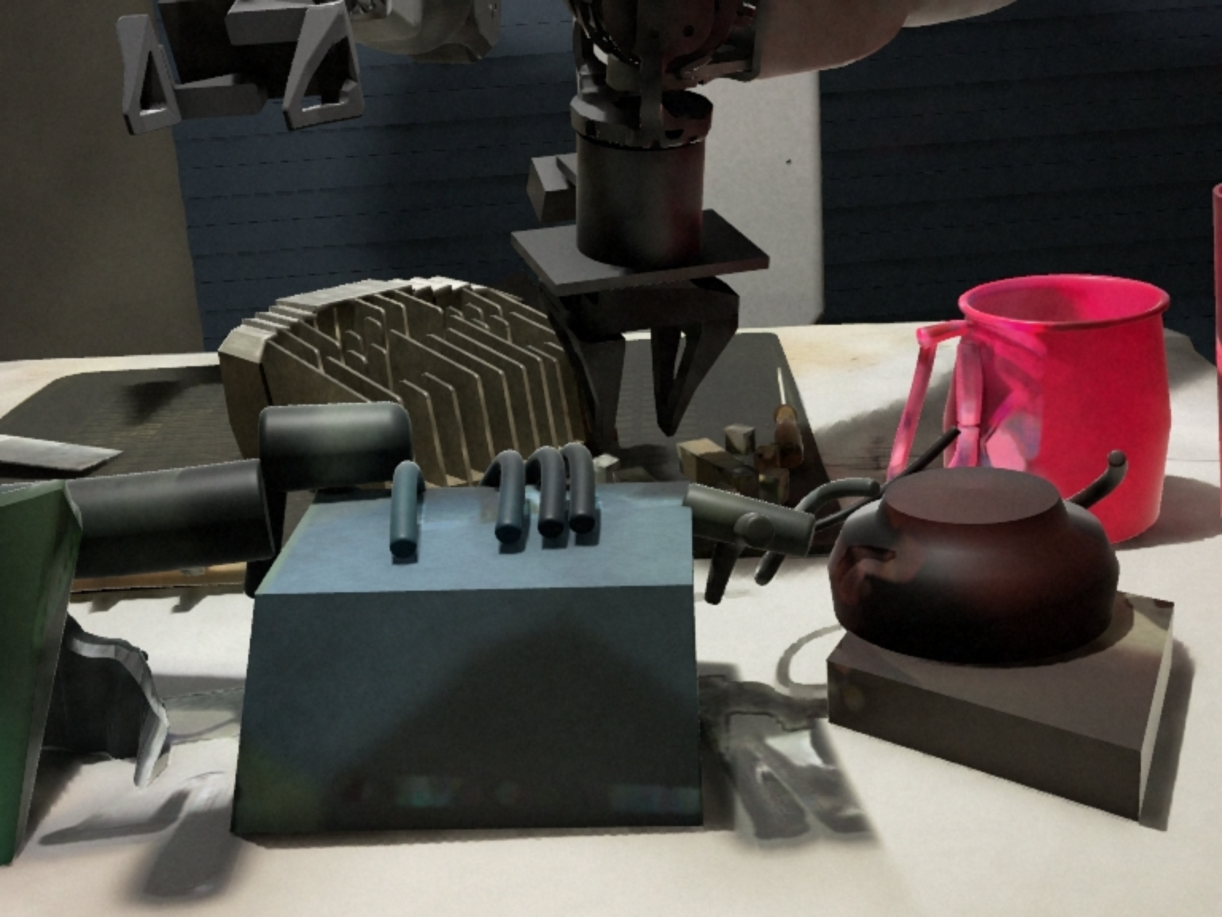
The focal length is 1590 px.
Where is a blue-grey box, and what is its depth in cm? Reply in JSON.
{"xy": [478, 647], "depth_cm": 51.5}
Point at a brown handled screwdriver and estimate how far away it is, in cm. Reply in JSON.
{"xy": [791, 417], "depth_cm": 90.0}
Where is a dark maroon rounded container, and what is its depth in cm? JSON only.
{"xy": [1022, 597], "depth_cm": 55.5}
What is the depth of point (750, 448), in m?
0.874
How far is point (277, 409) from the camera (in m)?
0.603
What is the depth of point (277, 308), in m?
0.906
